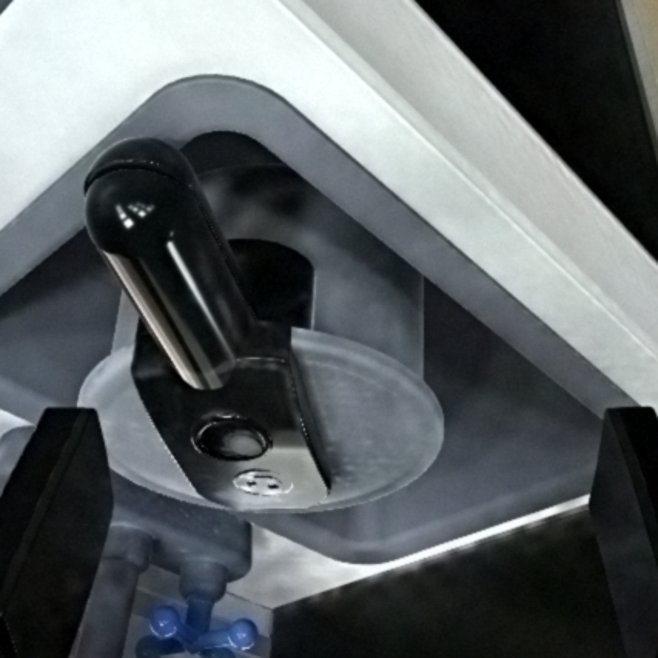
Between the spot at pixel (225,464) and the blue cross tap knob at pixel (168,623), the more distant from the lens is the blue cross tap knob at pixel (168,623).
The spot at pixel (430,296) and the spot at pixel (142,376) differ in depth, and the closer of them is the spot at pixel (142,376).
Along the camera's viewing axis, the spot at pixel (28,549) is 11 cm out.
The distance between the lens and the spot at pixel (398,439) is 31 cm.
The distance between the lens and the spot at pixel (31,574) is 11 cm.
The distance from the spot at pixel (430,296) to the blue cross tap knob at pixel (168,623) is 18 cm.
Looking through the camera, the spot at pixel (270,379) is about 27 cm away.
